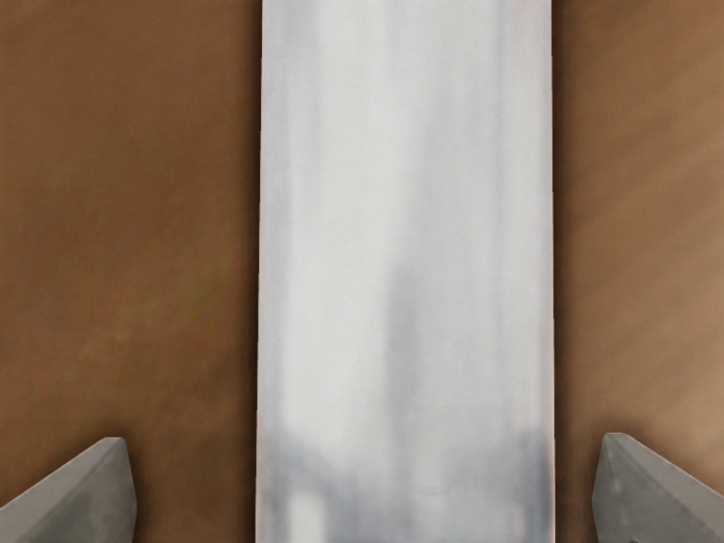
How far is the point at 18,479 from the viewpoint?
0.399 feet

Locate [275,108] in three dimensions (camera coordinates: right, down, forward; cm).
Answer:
(-1.3, -2.4, 11.4)

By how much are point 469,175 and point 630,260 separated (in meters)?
0.033

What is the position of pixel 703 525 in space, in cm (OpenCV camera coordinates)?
(3.5, 2.6, 8.1)

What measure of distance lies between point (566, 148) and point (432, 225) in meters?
0.032

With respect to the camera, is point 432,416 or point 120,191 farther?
point 120,191

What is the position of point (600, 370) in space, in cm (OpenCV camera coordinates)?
(3.7, 1.5, 12.2)

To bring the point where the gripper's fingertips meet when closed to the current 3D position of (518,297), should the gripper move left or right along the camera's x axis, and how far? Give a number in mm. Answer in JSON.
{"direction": "right", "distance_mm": 21}

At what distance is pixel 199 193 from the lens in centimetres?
12.5

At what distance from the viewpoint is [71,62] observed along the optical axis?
0.126m

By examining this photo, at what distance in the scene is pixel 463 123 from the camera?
0.355 feet

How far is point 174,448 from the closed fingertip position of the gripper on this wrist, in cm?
3.0

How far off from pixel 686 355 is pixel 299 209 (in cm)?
6.4

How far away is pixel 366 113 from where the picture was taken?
4.26 inches

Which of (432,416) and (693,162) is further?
(693,162)

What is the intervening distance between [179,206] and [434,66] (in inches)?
1.80

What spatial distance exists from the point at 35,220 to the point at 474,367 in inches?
2.85

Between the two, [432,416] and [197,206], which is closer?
[432,416]

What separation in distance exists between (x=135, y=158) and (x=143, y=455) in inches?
1.83

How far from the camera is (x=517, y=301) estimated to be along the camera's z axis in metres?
0.109

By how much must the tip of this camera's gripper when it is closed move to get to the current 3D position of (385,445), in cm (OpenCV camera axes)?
(0.3, -0.6, -1.0)

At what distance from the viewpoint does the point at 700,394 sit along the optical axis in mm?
122

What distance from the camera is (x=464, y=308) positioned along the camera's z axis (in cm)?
10.6

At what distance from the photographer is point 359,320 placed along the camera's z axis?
106 millimetres
